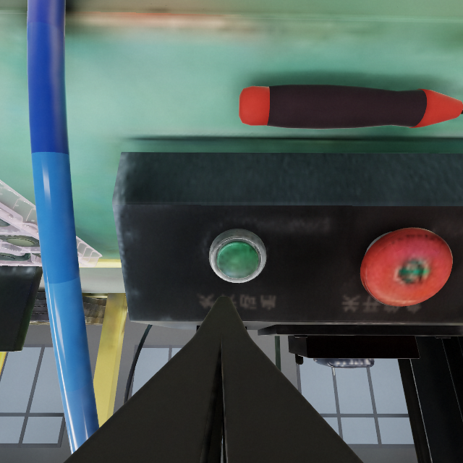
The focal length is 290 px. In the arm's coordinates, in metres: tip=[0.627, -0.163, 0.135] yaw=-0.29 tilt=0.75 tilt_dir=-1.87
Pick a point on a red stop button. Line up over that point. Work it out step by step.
Red stop button: pixel (418, 257)
Where the gripper would land: (227, 130)
Error right in the picture ≈ 0.085 m
Error up in the picture ≈ -0.007 m
Picture right, in the arm's axes = (cos(yaw), sin(yaw)) = (cos(-0.29), sin(-0.29)) = (0.958, -0.286)
Picture up, in the arm's axes = (-sin(yaw), cos(yaw)) = (0.286, 0.958)
Move = error right × picture right + error up × picture up = 0.085 × (0.958, -0.286) + (-0.007) × (0.286, 0.958) = (0.079, -0.031) m
Goal = tip + move = (0.627, -0.163) + (0.079, -0.031) = (0.706, -0.194) m
Length of the move = √(0.079² + (-0.031)²) = 0.085 m
Lined up before moving (within 0.02 m)? 0.085 ≥ 0.02, so no
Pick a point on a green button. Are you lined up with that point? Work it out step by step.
Green button: pixel (231, 258)
Where the gripper would land: (227, 130)
Error right in the picture ≈ 0.003 m
Error up in the picture ≈ -0.019 m
Picture right, in the arm's axes = (cos(yaw), sin(yaw)) = (cos(-0.29), sin(-0.29)) = (0.958, -0.286)
Picture up, in the arm's axes = (-sin(yaw), cos(yaw)) = (0.286, 0.958)
Move = error right × picture right + error up × picture up = 0.003 × (0.958, -0.286) + (-0.019) × (0.286, 0.958) = (-0.003, -0.019) m
Goal = tip + move = (0.627, -0.163) + (-0.003, -0.019) = (0.624, -0.182) m
Length of the move = √((-0.003)² + (-0.019)²) = 0.019 m
Lined up (within 0.02 m)? 0.019 < 0.02, so yes
